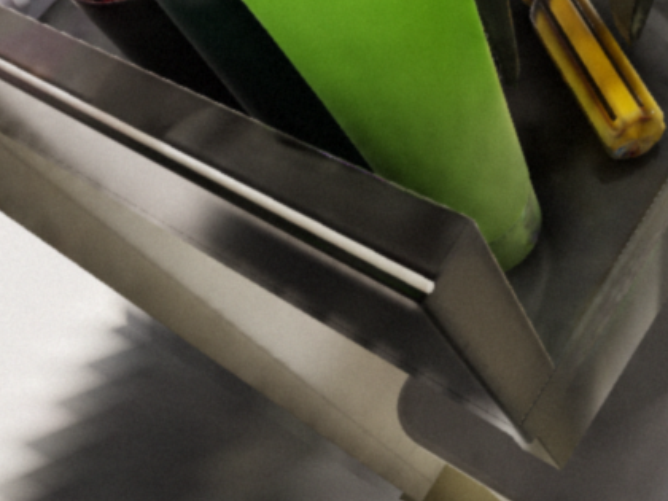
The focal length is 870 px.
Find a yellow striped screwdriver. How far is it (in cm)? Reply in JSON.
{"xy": [633, 132], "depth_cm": 27.9}
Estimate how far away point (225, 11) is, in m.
0.226
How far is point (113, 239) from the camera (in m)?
0.630
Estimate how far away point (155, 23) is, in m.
0.280
